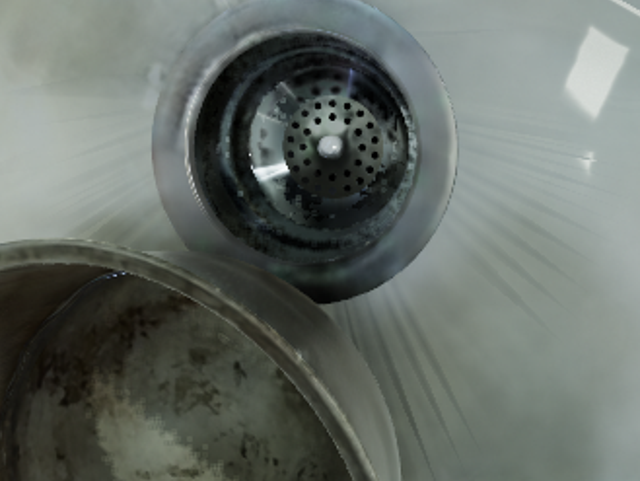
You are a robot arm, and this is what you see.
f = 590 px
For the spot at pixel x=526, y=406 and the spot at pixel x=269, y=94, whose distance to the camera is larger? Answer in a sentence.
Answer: Depth comparison of the spot at pixel x=526, y=406 and the spot at pixel x=269, y=94: the farther is the spot at pixel x=269, y=94.
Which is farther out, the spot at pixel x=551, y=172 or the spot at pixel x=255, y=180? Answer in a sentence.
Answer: Of the spot at pixel x=551, y=172 and the spot at pixel x=255, y=180, the camera is farther from the spot at pixel x=255, y=180.
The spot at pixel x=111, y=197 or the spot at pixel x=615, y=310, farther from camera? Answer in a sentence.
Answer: Comparing the spot at pixel x=111, y=197 with the spot at pixel x=615, y=310, the object at greater depth is the spot at pixel x=111, y=197.
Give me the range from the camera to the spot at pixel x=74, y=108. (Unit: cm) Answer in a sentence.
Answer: From where the picture was taken, the spot at pixel x=74, y=108 is about 23.3 centimetres away.
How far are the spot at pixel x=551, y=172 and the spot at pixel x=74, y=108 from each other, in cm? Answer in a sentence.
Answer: distance from the spot at pixel x=551, y=172 to the spot at pixel x=74, y=108 is roughly 17.8 centimetres
